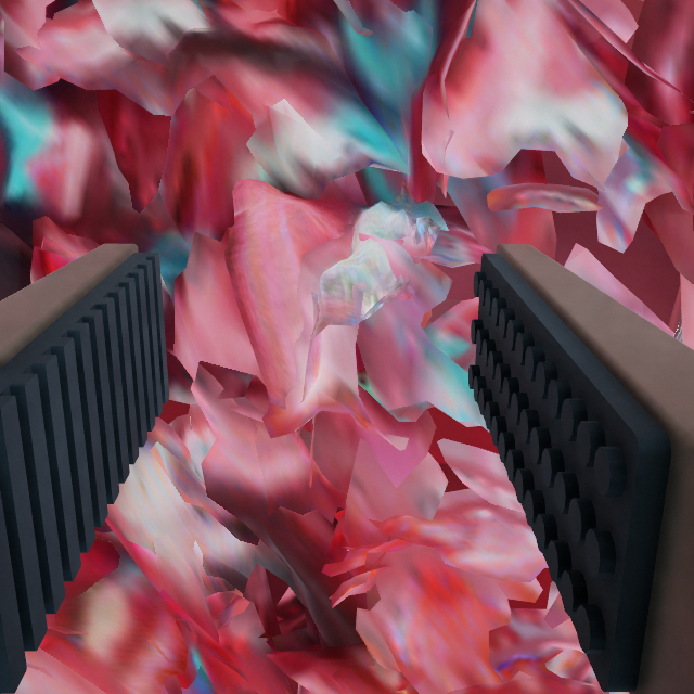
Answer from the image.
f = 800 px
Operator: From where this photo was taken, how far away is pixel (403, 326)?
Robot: approximately 12.1 centimeters
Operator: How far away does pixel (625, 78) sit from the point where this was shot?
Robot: approximately 13.1 centimeters
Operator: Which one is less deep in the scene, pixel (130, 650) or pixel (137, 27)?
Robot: pixel (137, 27)
